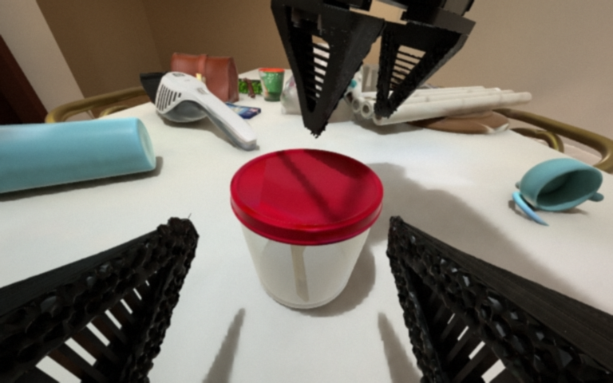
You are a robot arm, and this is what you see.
fingertips to the light blue water bottle located at (x=27, y=159) under 500mm? (yes/no) -> yes
fingertips to point (x=357, y=3) under 300mm? (yes/no) -> yes
fingertips to point (x=90, y=231) under 200mm? (yes/no) -> no
